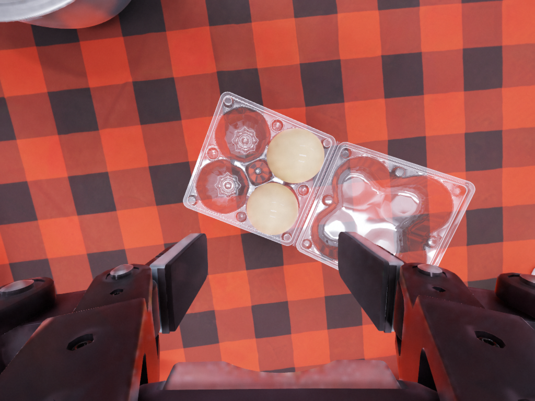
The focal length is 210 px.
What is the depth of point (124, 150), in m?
0.205
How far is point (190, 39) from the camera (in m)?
0.195
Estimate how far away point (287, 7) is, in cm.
19.4
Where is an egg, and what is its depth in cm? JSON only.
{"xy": [269, 216], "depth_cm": 14.8}
